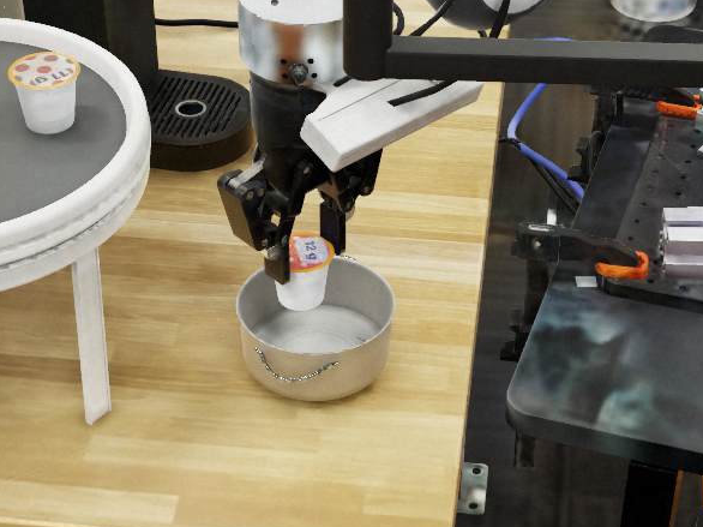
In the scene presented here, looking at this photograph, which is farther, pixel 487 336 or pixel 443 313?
pixel 487 336

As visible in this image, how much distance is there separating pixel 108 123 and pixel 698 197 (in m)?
0.523

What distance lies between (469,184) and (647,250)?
0.188 m

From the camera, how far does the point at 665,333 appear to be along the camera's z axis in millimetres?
1353

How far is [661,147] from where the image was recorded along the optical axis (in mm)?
1536

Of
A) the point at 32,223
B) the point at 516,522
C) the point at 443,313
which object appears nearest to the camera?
the point at 32,223

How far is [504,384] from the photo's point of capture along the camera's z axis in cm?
242.9

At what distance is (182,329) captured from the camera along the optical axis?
136.9 centimetres

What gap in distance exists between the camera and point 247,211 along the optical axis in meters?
1.198

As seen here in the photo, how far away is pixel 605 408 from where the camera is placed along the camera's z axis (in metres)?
1.284

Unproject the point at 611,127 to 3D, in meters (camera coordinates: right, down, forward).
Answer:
(0.238, -0.124, 1.583)

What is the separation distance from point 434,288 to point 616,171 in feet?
0.746

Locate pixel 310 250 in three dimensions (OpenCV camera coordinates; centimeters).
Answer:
(-3.1, -1.0, 129.1)

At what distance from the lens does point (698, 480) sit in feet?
7.477

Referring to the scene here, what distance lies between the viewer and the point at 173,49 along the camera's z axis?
171.4 centimetres

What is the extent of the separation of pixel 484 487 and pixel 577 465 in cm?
13.6

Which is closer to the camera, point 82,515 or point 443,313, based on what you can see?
point 82,515

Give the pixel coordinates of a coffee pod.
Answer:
(34,85)
